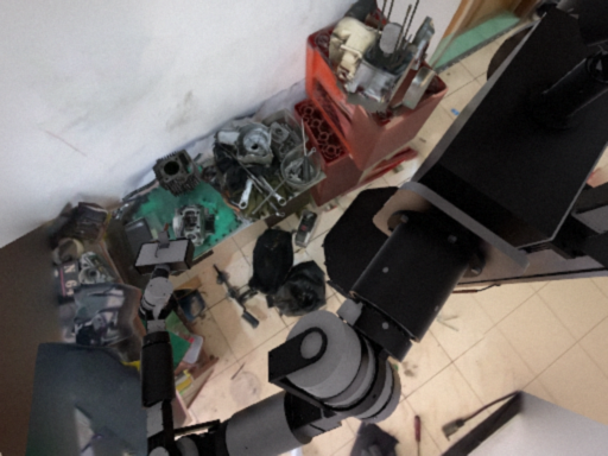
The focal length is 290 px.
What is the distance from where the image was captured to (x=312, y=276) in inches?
56.19

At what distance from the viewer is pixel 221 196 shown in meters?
1.06

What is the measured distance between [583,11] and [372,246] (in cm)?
102.9

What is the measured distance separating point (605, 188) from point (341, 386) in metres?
0.49

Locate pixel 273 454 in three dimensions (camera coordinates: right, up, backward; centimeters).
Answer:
(-4.8, -36.0, -46.3)

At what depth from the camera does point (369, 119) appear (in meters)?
0.85

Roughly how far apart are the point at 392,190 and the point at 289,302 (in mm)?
698

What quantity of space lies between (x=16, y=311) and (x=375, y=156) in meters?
1.24

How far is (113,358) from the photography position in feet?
2.58

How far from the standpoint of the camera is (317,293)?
1.44m

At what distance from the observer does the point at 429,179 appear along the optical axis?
0.41m

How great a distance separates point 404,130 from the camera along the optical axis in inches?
37.74

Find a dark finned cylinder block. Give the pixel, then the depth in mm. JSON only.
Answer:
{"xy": [173, 182], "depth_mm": 994}

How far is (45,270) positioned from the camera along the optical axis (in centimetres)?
90.6

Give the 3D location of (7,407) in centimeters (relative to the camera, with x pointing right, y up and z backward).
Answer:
(-83.0, -50.4, -81.4)

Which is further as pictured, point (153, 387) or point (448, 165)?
point (153, 387)

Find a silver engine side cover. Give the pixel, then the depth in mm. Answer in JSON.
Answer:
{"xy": [241, 141], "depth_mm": 1010}

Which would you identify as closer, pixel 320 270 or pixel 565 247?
pixel 565 247

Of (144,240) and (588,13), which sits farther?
(144,240)

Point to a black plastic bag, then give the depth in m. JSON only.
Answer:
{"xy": [296, 292], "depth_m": 1.404}
